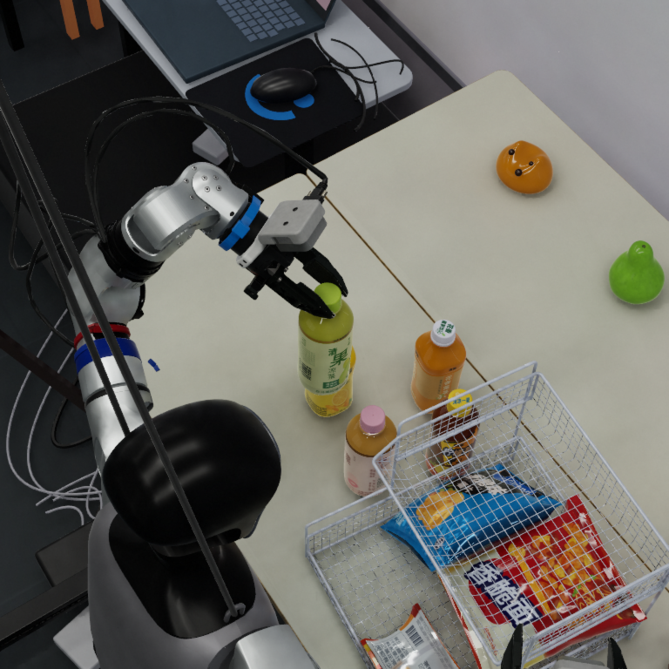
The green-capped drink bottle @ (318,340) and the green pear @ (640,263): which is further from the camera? green pear
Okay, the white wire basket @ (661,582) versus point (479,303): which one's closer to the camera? white wire basket @ (661,582)
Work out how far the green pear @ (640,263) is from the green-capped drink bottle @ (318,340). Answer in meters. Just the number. 0.59
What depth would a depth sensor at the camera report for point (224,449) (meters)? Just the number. 0.94
